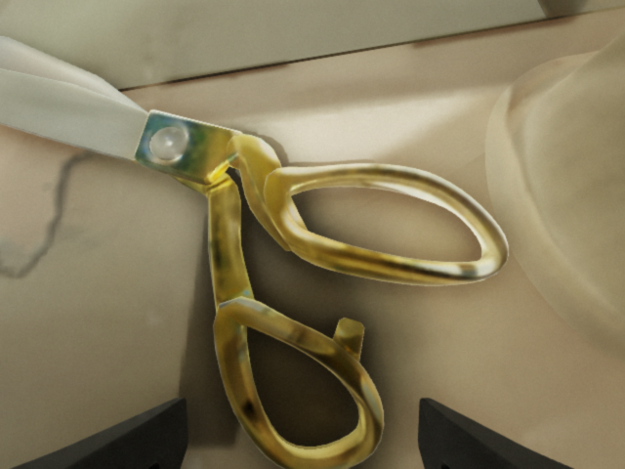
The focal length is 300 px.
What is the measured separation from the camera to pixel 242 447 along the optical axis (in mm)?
96

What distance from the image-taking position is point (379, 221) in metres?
0.115

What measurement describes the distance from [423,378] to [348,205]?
0.066 meters

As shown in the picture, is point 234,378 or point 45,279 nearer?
point 234,378

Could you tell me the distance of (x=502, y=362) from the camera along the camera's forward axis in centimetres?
10.1

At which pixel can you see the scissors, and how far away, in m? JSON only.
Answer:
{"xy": [8, 95], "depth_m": 0.121}

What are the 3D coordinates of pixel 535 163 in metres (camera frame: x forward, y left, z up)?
(0.106, -0.080, 0.025)

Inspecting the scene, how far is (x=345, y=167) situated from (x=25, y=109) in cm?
12.8

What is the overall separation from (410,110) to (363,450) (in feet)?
0.410

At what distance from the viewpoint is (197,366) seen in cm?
10.2

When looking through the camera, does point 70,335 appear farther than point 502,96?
No

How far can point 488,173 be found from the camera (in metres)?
0.119

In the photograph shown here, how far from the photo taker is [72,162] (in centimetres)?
12.4

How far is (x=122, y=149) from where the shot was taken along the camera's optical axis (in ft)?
0.369

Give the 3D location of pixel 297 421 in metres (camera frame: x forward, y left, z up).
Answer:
(0.097, 0.005, -0.061)

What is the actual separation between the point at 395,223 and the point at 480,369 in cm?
5.8

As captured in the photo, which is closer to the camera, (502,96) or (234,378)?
(234,378)

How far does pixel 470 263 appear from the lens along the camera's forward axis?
94mm
